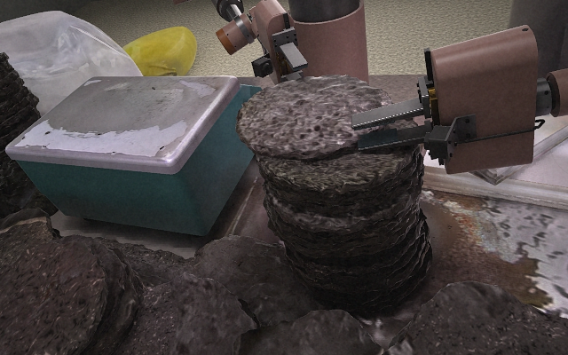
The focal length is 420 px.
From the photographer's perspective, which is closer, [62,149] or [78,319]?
[78,319]

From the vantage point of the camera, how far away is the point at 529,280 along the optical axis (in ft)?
1.785

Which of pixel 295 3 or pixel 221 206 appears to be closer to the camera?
pixel 221 206

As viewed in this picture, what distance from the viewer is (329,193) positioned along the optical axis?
44.4cm

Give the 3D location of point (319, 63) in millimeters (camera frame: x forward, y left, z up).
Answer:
(958, -80, 260)

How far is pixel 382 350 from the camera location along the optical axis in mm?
421

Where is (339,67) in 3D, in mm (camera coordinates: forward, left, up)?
(959, -126, 252)

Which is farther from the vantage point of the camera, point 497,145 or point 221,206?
point 221,206

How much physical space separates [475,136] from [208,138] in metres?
0.383

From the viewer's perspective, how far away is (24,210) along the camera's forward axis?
2.185 feet

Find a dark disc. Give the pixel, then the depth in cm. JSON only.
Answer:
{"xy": [318, 127], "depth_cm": 50.2}

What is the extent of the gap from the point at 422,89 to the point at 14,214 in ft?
2.075

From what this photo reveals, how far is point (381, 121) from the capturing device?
17.06 inches

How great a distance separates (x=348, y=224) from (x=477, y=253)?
0.831 ft

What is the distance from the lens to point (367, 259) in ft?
1.661

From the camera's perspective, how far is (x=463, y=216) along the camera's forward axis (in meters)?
0.642

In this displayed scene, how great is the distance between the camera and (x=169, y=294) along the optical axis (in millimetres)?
536

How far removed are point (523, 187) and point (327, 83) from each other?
1.073 feet

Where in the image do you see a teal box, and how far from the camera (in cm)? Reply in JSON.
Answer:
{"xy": [182, 177], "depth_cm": 59.4}
